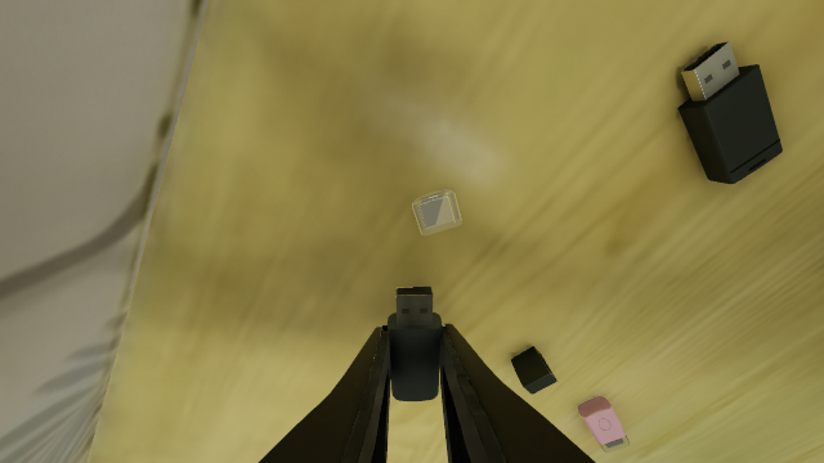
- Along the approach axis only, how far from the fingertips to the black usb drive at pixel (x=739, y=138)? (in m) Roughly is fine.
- Approx. 0.03 m
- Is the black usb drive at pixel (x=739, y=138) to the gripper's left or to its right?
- Right
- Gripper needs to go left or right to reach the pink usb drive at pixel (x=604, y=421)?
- Right
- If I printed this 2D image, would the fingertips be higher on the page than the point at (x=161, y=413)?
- Yes
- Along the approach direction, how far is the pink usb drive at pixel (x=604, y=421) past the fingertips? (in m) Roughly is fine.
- Approx. 0.03 m
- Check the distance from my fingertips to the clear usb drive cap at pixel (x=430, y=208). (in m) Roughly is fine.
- Approx. 0.05 m
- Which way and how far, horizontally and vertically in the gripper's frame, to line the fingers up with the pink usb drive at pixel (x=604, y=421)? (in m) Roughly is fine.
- Right by 0.13 m; down by 0.11 m
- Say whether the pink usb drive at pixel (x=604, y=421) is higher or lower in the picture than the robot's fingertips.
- Lower
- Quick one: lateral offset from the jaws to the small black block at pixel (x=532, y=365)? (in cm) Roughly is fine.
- Right by 7 cm
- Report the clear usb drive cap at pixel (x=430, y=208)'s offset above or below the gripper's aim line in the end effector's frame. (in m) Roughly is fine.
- Up by 0.04 m
